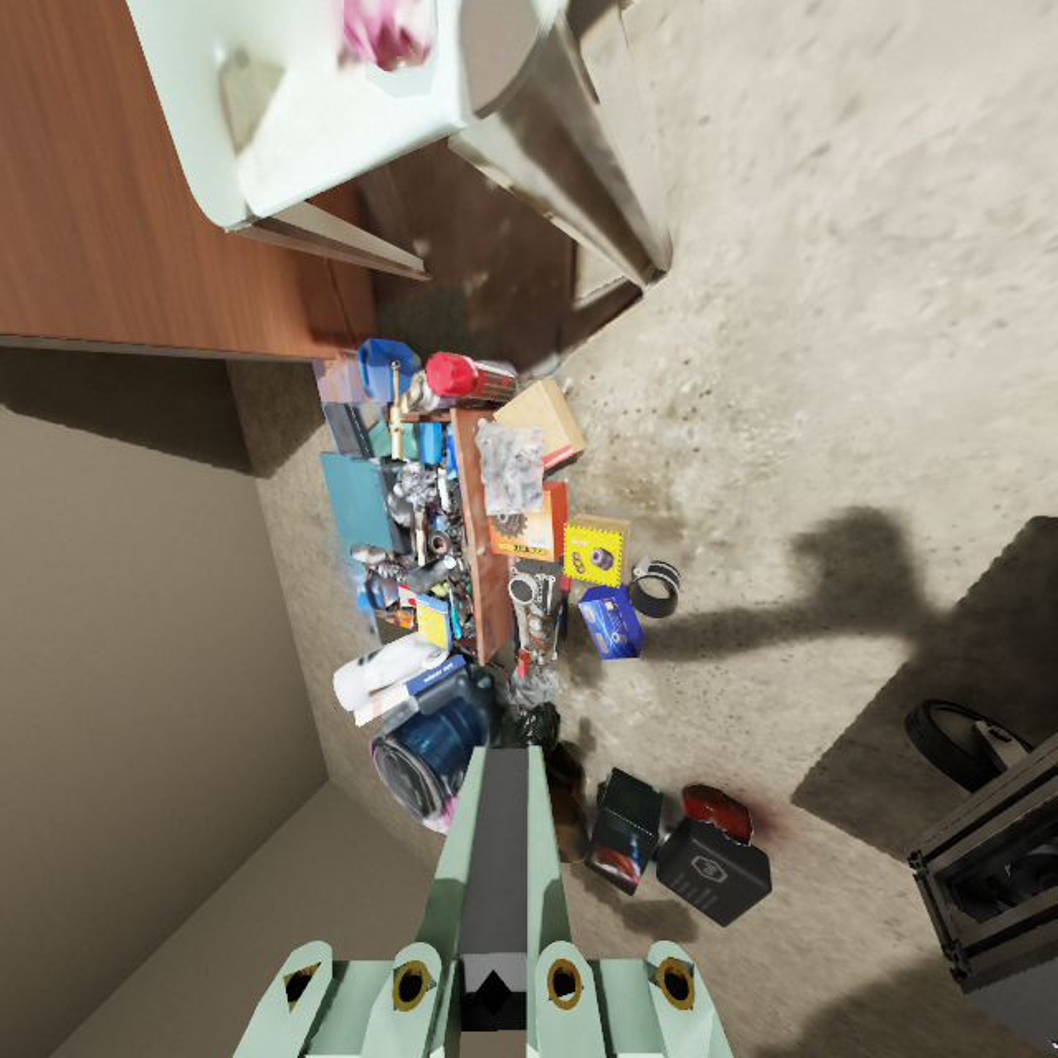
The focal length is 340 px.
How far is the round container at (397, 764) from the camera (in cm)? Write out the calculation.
Real span ≈ 28.5 cm
Edges: (380, 742), (446, 829)
Apparent span = √((446 − 380)² + (829 − 742)²) = 109 px
Distance = focal length × real span / apparent span = 340 × 28.5 / 109 = 88.9 cm
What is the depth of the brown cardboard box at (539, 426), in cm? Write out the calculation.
Real span ≈ 15.2 cm
Edges: (521, 393), (558, 462)
Apparent span = √((558 − 521)² + (462 − 393)²) = 78 px
Distance = focal length × real span / apparent span = 340 × 15.2 / 78 = 66.3 cm
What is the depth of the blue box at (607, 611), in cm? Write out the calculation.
Real span ≈ 16.5 cm
Edges: (597, 587), (627, 657)
Apparent span = √((627 − 597)² + (657 − 587)²) = 76 px
Distance = focal length × real span / apparent span = 340 × 16.5 / 76 = 73.8 cm
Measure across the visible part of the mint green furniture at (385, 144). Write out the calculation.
Real span ≈ 49.4 cm
Edges: (175, 144), (649, 144)
Apparent span = 649 − 175 = 474 px
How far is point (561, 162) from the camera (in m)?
0.312
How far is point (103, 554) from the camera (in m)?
1.104
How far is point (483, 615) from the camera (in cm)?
84.2
